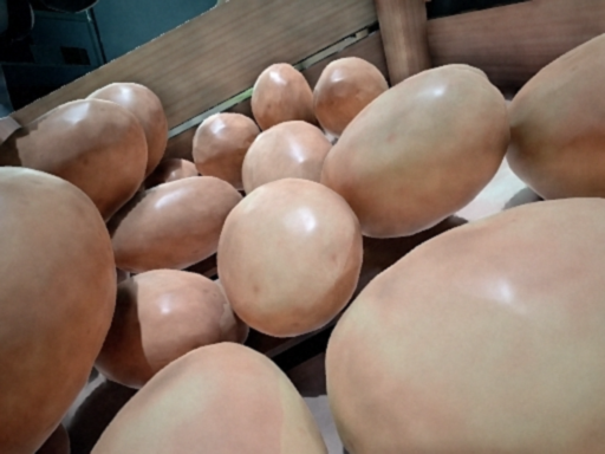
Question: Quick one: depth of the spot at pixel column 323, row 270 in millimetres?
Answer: 78 millimeters

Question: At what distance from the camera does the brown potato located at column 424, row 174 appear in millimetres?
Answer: 82 millimeters

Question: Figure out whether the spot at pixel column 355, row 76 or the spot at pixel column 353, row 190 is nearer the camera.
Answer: The spot at pixel column 353, row 190

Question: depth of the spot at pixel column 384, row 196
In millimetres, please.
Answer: 92 millimeters

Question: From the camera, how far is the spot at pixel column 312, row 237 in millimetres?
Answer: 79 millimeters

